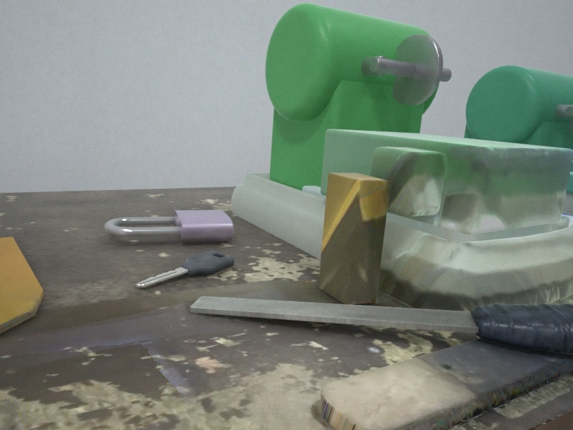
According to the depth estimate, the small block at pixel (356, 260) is 293 millimetres from the camera.
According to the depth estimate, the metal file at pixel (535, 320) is 235 millimetres from the camera.
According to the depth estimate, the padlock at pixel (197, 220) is 404 millimetres from the camera.
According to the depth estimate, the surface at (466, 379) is 208 millimetres from the camera.
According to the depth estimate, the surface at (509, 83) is 577 millimetres from the camera.
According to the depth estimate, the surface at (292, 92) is 424 millimetres from the camera.
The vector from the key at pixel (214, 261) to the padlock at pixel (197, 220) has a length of 73 millimetres.
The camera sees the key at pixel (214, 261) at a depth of 341 millimetres.
